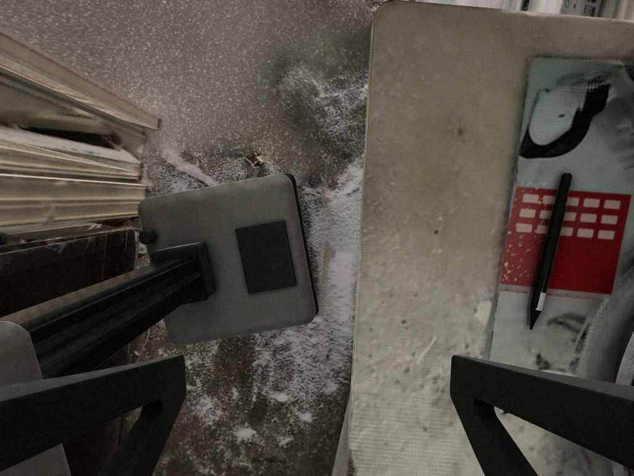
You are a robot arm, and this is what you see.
What's the sideways correction so the jaws line up with the black pen located at (545, 272)? In mm, please.
Answer: Right 185 millimeters
What's the approach distance from the fingertips to the black pen located at (545, 272)? In mm, please.
Answer: 144 millimeters
How far would my fingertips travel in a straight line to get to the spot at (559, 365)? In mm, please.
Answer: 269 millimeters
Camera view: the spot at (573, 62) left or right of the gripper?
Answer: Right
Up or down relative to the camera picture to get the arm pointing at the spot at (543, 171)?
Answer: Up
I need the approach-axis distance from the fingertips to the spot at (543, 171). In mm, please.
Answer: 156 millimeters
For the gripper to line up with the spot at (573, 62), what vertical move in the end effector's frame is needed? In mm, please.
Answer: Up 166 millimeters
